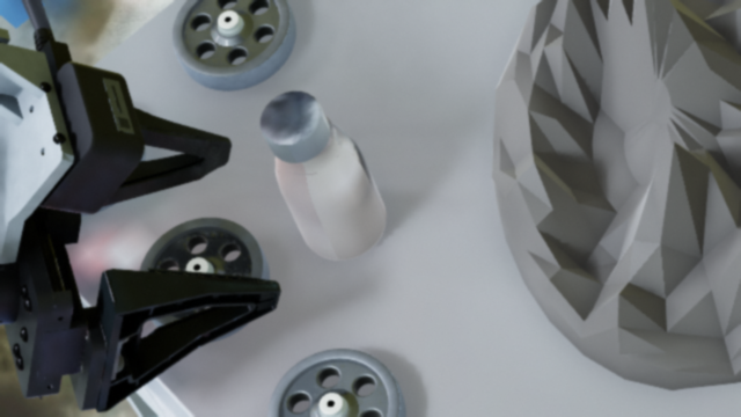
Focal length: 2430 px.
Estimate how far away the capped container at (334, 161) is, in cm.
98.3
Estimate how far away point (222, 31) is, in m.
1.07
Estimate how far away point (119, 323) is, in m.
0.90
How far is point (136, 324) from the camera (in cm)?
91.6
